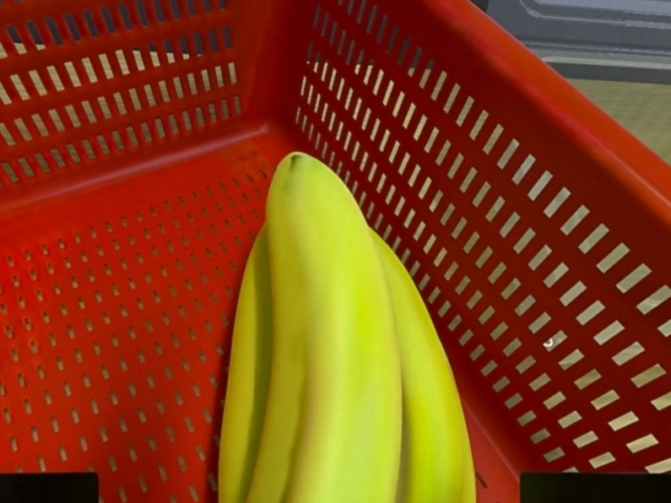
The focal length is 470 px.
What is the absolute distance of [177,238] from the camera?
0.741ft

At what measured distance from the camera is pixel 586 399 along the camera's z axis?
0.15 meters

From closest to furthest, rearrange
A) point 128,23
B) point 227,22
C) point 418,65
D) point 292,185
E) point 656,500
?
point 656,500 → point 292,185 → point 418,65 → point 227,22 → point 128,23

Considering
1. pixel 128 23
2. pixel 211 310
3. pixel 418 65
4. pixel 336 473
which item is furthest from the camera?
pixel 128 23

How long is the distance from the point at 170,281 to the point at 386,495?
0.479ft

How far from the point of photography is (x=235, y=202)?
0.24m

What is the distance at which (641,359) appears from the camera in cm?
13.1

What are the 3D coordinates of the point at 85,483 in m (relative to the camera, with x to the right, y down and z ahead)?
(-0.051, 0.048, 0.094)

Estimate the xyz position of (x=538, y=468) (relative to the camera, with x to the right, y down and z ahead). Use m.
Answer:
(0.076, 0.081, 0.176)

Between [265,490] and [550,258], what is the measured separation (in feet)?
0.35

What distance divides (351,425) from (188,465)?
0.10m

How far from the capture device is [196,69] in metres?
0.23

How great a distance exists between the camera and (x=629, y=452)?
142 mm

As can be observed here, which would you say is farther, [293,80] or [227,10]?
[293,80]

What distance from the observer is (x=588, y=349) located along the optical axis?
5.69 inches

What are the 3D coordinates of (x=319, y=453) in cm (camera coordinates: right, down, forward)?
(-0.3, 4.2, 9.7)

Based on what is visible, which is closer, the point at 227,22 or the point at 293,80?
the point at 227,22

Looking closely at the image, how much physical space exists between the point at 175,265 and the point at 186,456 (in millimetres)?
85

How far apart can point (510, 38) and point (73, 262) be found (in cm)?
19.8

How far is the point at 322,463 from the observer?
0.10 meters

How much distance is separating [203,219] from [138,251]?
34mm

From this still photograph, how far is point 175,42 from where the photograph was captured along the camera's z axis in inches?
8.67

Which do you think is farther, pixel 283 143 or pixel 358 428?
pixel 283 143
